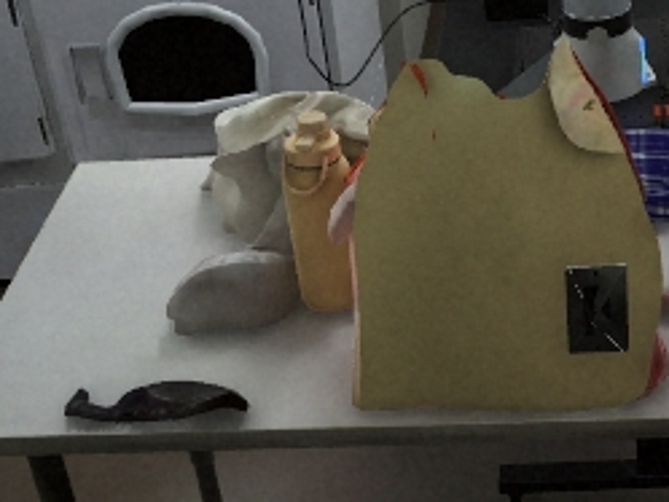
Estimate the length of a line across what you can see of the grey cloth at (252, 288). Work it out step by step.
True size ≈ 11.4 cm
Opposite edges: (224, 255), (280, 321)
Size in pixels = sqrt((280 - 224)^2 + (321 - 255)^2) = 87 px
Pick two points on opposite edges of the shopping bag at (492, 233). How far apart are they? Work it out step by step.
True size ≈ 40.0 cm
Opposite edges: (471, 78), (518, 410)
Size in pixels = sqrt((518 - 471)^2 + (410 - 78)^2) = 335 px
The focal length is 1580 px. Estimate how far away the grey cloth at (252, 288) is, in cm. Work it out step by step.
Distance = focal length * true size / size in pixels = 1580 * 11.4 / 87 = 207.0 cm
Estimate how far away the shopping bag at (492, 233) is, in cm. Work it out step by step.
Distance = focal length * true size / size in pixels = 1580 * 40.0 / 335 = 188.7 cm
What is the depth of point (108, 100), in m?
3.694
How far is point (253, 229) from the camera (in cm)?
228.5
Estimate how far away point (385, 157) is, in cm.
176.1
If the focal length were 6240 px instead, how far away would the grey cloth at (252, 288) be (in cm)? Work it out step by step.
Distance = focal length * true size / size in pixels = 6240 * 11.4 / 87 = 817.7 cm
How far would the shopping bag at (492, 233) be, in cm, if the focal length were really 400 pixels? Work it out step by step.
Distance = focal length * true size / size in pixels = 400 * 40.0 / 335 = 47.8 cm
